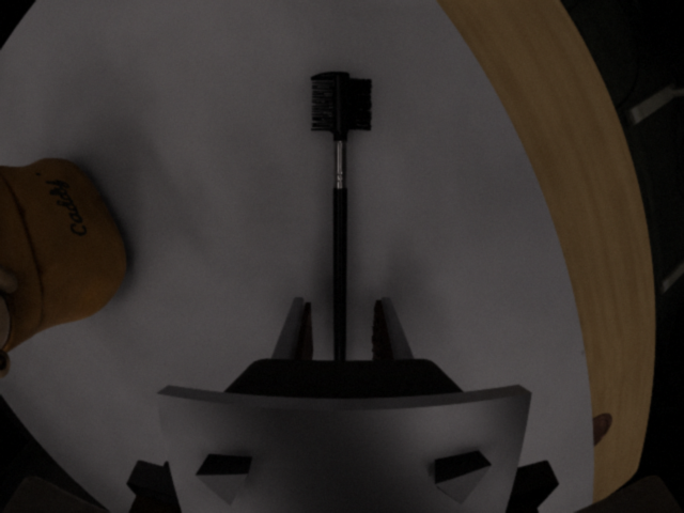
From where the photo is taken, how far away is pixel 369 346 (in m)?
0.154

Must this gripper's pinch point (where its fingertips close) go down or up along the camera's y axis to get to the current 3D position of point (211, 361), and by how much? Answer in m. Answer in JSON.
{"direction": "down", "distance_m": 0.028}

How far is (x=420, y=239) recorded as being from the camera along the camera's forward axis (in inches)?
5.49

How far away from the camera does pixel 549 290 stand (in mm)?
147

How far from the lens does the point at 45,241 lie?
0.084 metres

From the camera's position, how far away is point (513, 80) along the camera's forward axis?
0.454 feet

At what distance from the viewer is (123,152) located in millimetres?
127

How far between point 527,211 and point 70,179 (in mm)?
216

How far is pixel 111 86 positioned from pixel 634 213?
328 mm

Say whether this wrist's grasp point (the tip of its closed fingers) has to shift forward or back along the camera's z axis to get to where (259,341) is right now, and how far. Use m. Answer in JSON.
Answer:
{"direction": "forward", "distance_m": 0.024}

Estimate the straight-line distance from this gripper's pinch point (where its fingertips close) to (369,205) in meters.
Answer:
0.052

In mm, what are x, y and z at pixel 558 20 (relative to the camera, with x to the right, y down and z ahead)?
(131, -143, 126)

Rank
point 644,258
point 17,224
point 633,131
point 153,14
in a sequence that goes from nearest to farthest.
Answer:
point 17,224 → point 153,14 → point 644,258 → point 633,131

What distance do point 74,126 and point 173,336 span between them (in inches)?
5.13

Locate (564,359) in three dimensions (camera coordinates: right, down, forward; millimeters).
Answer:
(139, 64, 160)

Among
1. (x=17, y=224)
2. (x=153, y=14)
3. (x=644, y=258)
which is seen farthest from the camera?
(x=644, y=258)

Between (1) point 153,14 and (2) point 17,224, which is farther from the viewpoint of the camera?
(1) point 153,14

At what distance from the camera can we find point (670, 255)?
2.835ft

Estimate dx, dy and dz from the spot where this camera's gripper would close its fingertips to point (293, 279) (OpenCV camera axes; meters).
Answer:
(-0.022, -0.018, 0.016)

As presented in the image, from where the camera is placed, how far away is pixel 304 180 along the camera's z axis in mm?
133

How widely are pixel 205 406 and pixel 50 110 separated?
0.694 feet

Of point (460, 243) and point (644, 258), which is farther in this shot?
point (644, 258)

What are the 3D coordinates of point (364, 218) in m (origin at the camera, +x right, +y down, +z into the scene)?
(0.010, -0.016, 0.137)

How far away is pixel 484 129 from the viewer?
126 millimetres

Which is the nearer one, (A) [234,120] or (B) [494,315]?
(A) [234,120]

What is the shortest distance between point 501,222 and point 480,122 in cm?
4.7

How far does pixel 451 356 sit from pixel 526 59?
170 millimetres
